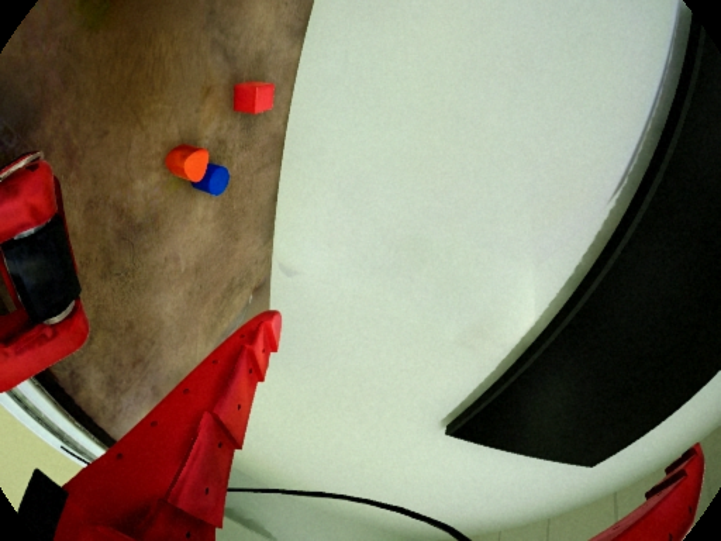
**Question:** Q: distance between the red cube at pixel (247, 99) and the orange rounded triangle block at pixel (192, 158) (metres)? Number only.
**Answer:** 0.113

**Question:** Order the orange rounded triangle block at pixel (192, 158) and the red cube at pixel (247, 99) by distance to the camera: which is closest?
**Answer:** orange rounded triangle block

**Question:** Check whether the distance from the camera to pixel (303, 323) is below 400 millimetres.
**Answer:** No

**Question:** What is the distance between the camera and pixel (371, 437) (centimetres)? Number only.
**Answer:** 99.4

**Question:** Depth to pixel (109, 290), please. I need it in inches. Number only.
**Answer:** 9.0

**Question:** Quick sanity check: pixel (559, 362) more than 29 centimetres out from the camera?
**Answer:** Yes

